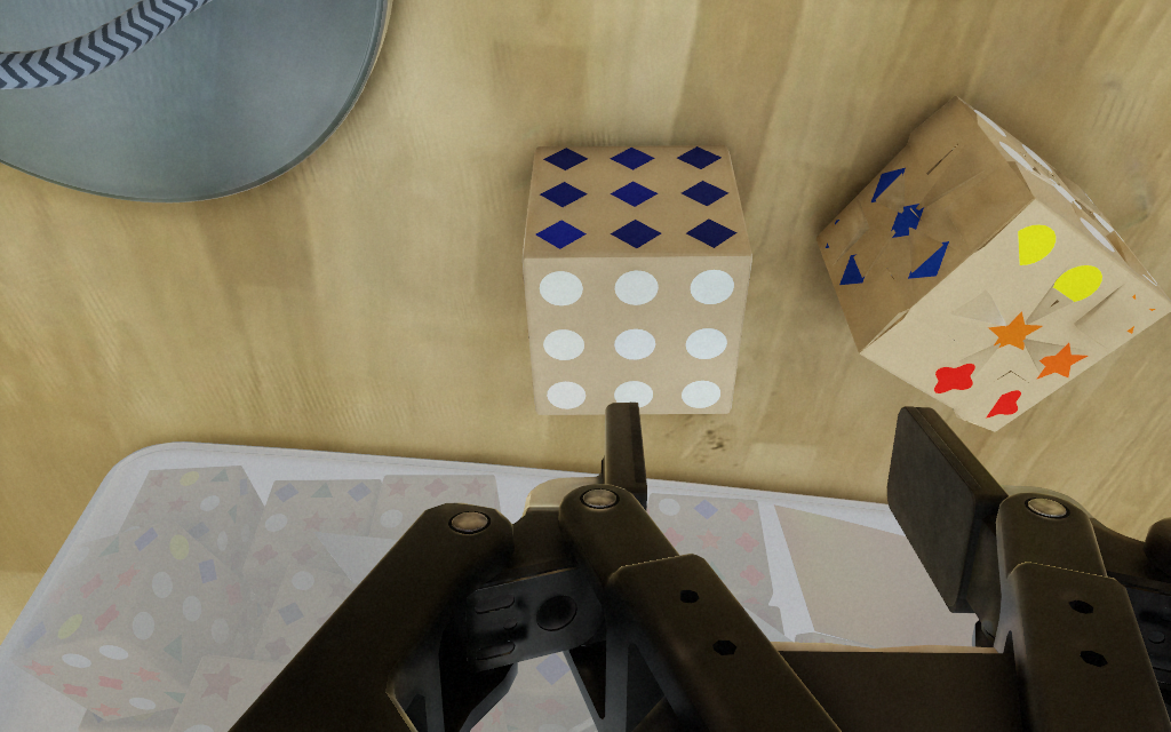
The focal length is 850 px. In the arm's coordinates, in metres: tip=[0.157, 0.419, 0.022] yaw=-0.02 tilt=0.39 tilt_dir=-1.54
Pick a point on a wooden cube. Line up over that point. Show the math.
Wooden cube: at (992, 287)
Spot straight below the gripper: (731, 288)
Offset right in the picture ≈ 0.063 m
Offset up in the picture ≈ 0.000 m
Picture right, in the arm's axes = (cos(yaw), sin(yaw)) = (cos(-0.02), sin(-0.02)) = (1.000, -0.020)
Picture up, in the arm's axes = (-sin(yaw), cos(yaw)) = (0.020, 1.000)
Move = offset right * picture right + offset up * picture up = 0.063 * (1.000, -0.020) + 0.000 * (0.020, 1.000) = (0.063, -0.001) m
Target = tip + move = (0.157, 0.419) + (0.063, -0.001) = (0.220, 0.418) m
Length of the move = sqrt(0.063^2 + (-0.001)^2) = 0.063 m
Lined up already (within 0.02 m)? 0.063 >= 0.02, so no
